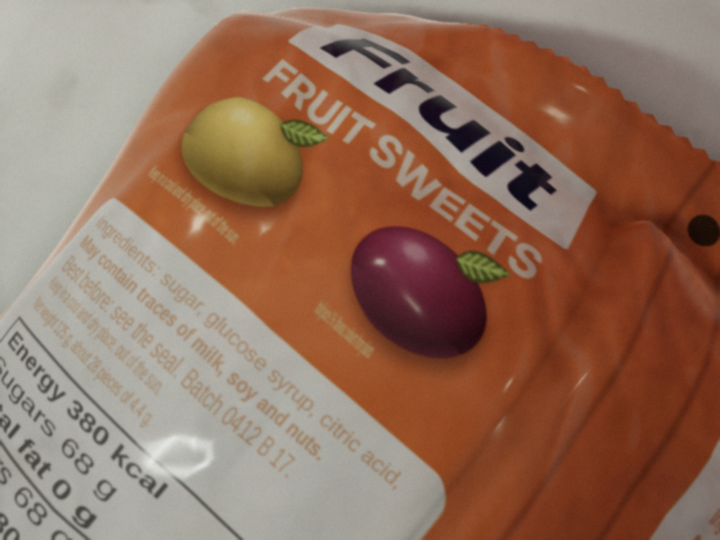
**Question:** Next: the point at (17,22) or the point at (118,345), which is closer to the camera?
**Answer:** point at (118,345)

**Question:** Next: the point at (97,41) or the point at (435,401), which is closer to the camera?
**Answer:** point at (435,401)

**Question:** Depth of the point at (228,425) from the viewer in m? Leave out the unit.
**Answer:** 0.069

